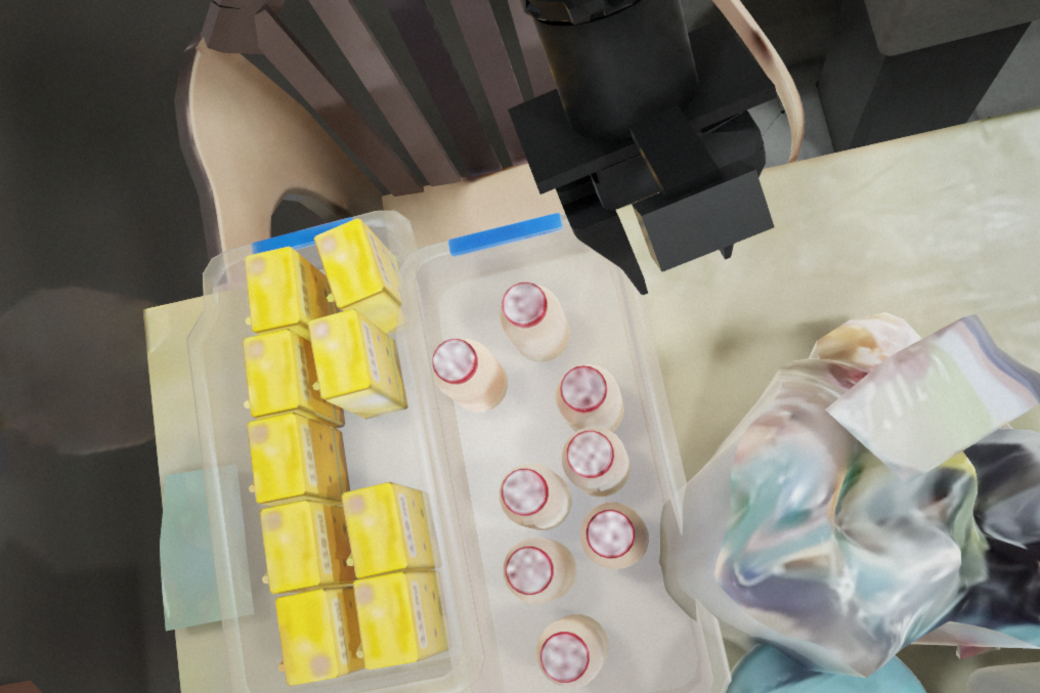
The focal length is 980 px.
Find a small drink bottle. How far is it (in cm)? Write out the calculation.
Pixel: (483, 388)
Endpoints: (447, 396), (490, 353)
Size in the image = √((490 - 447)² + (396 - 353)²) = 61 px
True size ≈ 3.6 cm
Distance = focal length × true size / size in the image = 980 × 3.6 / 61 = 57.8 cm
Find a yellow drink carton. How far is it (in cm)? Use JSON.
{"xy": [339, 346], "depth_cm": 57.1}
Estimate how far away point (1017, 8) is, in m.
0.76
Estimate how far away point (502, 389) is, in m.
0.61
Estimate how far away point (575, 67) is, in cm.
38.6
